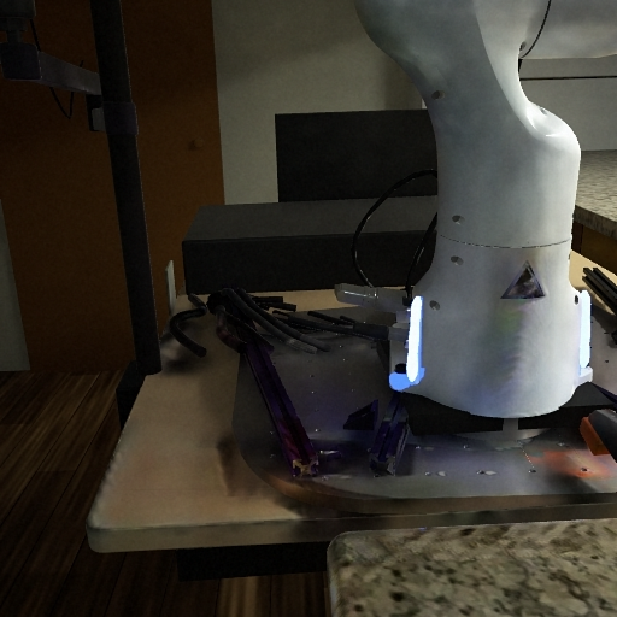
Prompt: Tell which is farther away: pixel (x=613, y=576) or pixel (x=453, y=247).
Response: pixel (x=453, y=247)

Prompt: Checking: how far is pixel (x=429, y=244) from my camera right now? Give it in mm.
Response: 1000

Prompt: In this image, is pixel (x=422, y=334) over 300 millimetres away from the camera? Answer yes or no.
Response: yes

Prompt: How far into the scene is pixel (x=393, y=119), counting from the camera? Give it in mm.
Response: 1200

